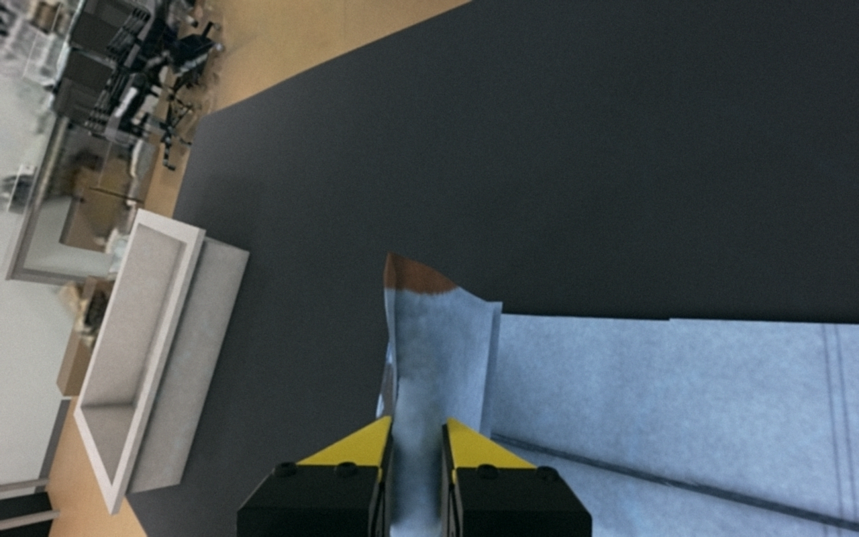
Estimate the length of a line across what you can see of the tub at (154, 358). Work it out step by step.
Actual size ≈ 35.3 cm
Opposite edges: (108, 509), (194, 226)
Apparent size = √((194 − 108)² + (509 − 226)²) = 296 px
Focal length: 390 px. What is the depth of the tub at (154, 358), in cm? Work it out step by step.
Distance = focal length × actual size ÷ apparent size = 390 × 35.3 ÷ 296 = 46.5 cm
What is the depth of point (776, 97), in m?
0.208
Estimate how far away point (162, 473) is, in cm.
50.3
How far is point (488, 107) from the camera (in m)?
0.328
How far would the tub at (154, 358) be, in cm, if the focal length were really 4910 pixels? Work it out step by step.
Distance = focal length × actual size ÷ apparent size = 4910 × 35.3 ÷ 296 = 585.6 cm
